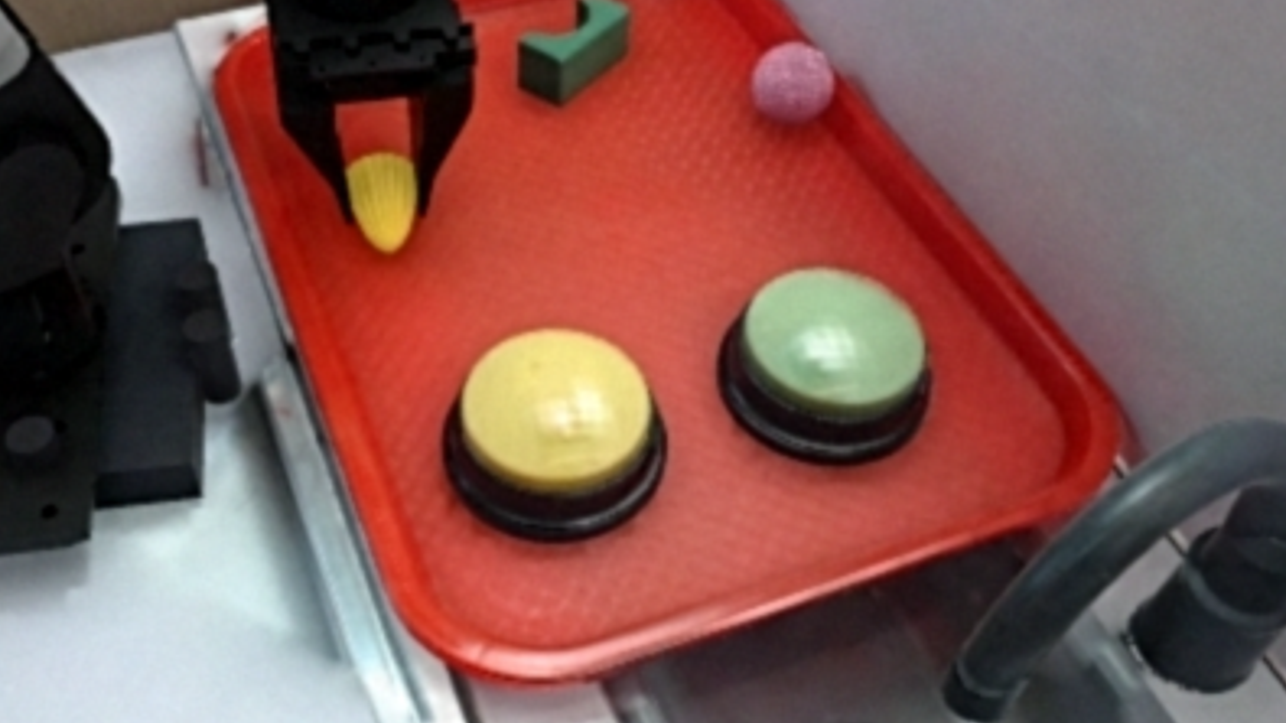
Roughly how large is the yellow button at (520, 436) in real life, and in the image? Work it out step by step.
Actual size ≈ 8.9 cm
Edges: (439, 436), (666, 436)
Size in the image = 666 - 439 = 227 px
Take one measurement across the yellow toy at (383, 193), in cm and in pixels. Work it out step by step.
Actual size ≈ 4.5 cm
Edges: (376, 153), (393, 250)
Size in the image = √((393 - 376)² + (250 - 153)²) = 98 px
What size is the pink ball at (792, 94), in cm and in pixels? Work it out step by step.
Actual size ≈ 4.1 cm
Edges: (792, 43), (792, 127)
Size in the image = 127 - 43 = 84 px
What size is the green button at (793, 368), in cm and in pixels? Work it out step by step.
Actual size ≈ 8.6 cm
Edges: (717, 368), (931, 368)
Size in the image = 931 - 717 = 214 px
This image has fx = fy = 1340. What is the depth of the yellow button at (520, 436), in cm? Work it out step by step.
Distance from the camera = focal length · actual size / size in the image = 1340 · 8.9 / 227 = 52.5 cm
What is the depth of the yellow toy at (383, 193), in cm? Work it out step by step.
Distance from the camera = focal length · actual size / size in the image = 1340 · 4.5 / 98 = 61.5 cm
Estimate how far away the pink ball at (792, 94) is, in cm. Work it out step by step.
Distance from the camera = focal length · actual size / size in the image = 1340 · 4.1 / 84 = 65.4 cm
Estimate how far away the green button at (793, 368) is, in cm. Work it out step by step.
Distance from the camera = focal length · actual size / size in the image = 1340 · 8.6 / 214 = 53.9 cm
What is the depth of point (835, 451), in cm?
52.9
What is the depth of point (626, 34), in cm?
70.1
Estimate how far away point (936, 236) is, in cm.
61.6
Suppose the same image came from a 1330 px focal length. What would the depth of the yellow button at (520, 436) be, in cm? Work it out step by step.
Distance from the camera = focal length · actual size / size in the image = 1330 · 8.9 / 227 = 52.1 cm
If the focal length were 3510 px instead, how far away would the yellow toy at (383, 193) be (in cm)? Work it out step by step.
Distance from the camera = focal length · actual size / size in the image = 3510 · 4.5 / 98 = 161.2 cm
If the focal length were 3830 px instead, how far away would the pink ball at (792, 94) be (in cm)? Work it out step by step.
Distance from the camera = focal length · actual size / size in the image = 3830 · 4.1 / 84 = 186.9 cm
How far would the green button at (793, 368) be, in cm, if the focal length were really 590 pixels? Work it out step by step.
Distance from the camera = focal length · actual size / size in the image = 590 · 8.6 / 214 = 23.7 cm
